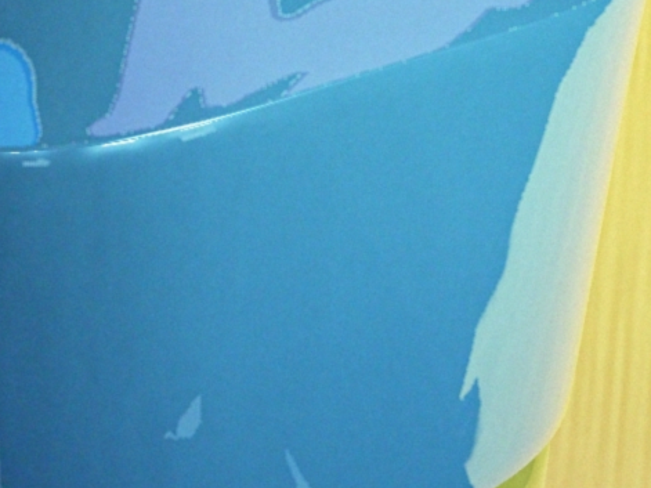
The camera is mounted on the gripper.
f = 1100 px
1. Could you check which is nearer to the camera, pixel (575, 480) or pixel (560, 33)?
pixel (560, 33)
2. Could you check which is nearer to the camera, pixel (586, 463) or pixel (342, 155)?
pixel (342, 155)
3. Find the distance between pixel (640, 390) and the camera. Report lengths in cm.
26.1 centimeters
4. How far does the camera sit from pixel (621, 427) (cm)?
25.9 centimeters
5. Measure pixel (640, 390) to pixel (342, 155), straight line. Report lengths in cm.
23.4 centimeters
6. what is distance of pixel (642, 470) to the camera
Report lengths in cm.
25.7 centimeters
